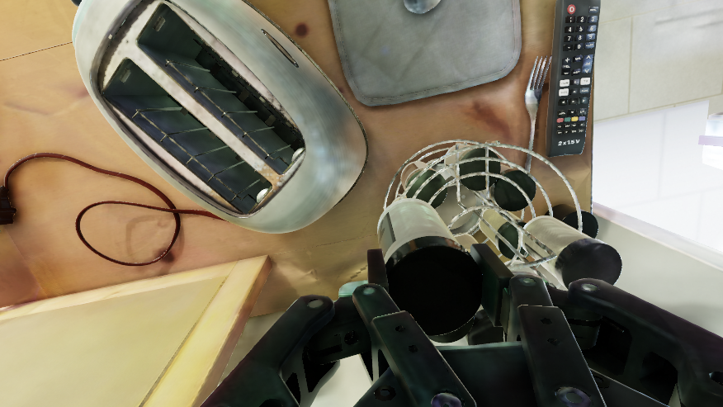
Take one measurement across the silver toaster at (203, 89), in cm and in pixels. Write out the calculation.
Physical size ≈ 17.5 cm
Edge pixels: (138, 155), (273, 21)
Size in pixels = sqrt((273 - 138)^2 + (155 - 21)^2) = 190 px
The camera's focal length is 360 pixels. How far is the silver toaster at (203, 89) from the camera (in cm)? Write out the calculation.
Distance = focal length * physical size / size in pixels = 360 * 17.5 / 190 = 33.2 cm
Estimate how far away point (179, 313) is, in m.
0.419
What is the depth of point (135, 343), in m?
0.379
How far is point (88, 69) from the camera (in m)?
0.272
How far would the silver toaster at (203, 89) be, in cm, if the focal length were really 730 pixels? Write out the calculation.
Distance = focal length * physical size / size in pixels = 730 * 17.5 / 190 = 67.2 cm
